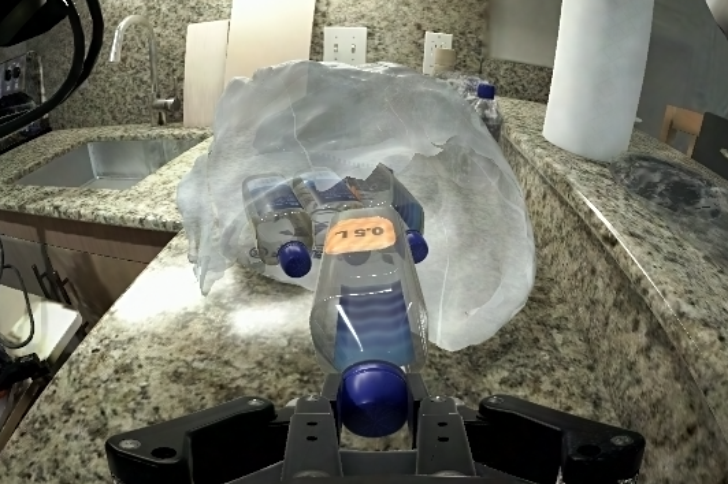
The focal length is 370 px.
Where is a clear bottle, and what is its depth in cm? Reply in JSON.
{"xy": [371, 308], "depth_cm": 16.9}
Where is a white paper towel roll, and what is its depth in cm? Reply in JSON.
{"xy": [594, 96], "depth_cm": 39.5}
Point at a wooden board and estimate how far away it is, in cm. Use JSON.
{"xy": [204, 73], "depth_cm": 91.1}
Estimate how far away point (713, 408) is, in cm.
11.4
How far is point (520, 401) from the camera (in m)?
0.102
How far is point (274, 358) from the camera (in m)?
0.277
